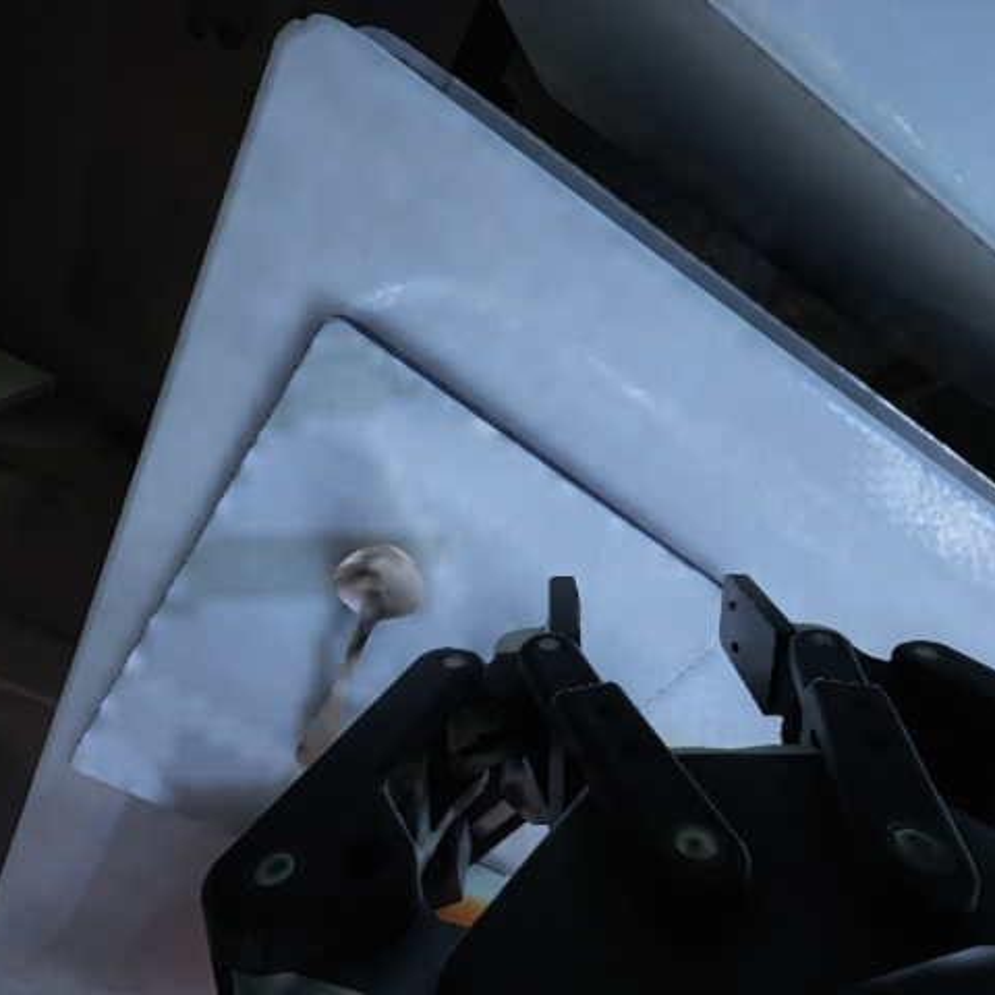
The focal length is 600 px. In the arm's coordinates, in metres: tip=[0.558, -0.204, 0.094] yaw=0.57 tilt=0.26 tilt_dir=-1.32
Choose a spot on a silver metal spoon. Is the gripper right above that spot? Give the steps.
Silver metal spoon: at (376, 569)
Spot straight below the gripper: (631, 491)
Offset right in the picture: about -0.099 m
Offset up in the picture: about -0.033 m
Picture right, in the arm's axes = (cos(yaw), sin(yaw)) = (cos(0.57), sin(0.57)) = (0.842, 0.540)
Picture up, in the arm's axes = (-sin(yaw), cos(yaw)) = (-0.540, 0.842)
Move = offset right * picture right + offset up * picture up = -0.099 * (0.842, 0.540) + (-0.033) * (-0.540, 0.842) = (-0.066, -0.081) m
Target = tip + move = (0.558, -0.204) + (-0.066, -0.081) = (0.492, -0.285) m
Distance to move = sqrt((-0.066)^2 + (-0.081)^2) = 0.104 m
Lined up (within 0.02 m)? 0.104 >= 0.02, so no
